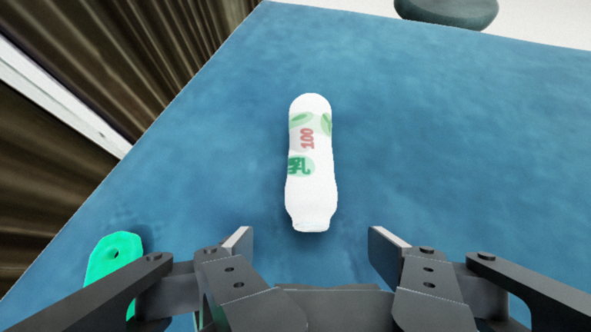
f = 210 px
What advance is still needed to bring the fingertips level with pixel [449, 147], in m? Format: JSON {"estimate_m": 0.059}
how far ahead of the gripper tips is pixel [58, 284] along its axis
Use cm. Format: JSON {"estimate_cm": 0.8}
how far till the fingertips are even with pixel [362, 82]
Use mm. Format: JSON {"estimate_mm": 98}
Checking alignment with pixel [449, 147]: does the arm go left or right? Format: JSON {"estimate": "right"}
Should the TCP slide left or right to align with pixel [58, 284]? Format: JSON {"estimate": "left"}
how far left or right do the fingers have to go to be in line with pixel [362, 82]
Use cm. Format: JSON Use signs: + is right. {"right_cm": 6.4}
